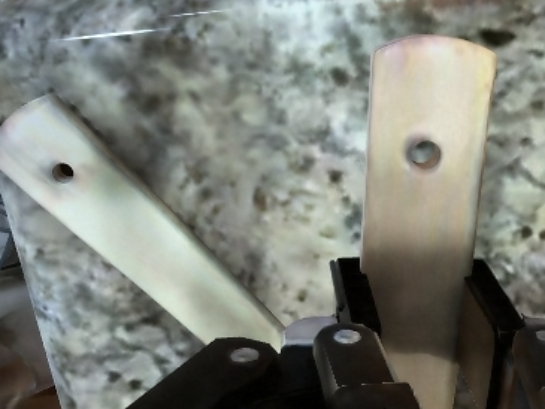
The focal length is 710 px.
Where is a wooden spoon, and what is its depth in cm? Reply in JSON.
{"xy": [403, 264], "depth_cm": 15.7}
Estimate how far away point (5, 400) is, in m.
0.567
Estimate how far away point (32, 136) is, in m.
0.205
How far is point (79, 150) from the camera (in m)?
0.208
